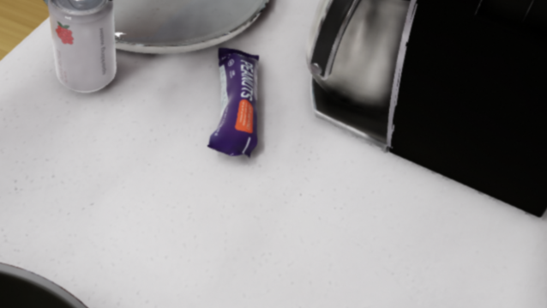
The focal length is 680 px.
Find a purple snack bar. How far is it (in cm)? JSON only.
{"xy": [238, 88], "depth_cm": 66.9}
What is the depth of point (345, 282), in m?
0.56
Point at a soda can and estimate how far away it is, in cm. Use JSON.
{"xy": [75, 20], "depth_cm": 60.0}
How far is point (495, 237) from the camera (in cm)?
61.9
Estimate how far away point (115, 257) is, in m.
0.55
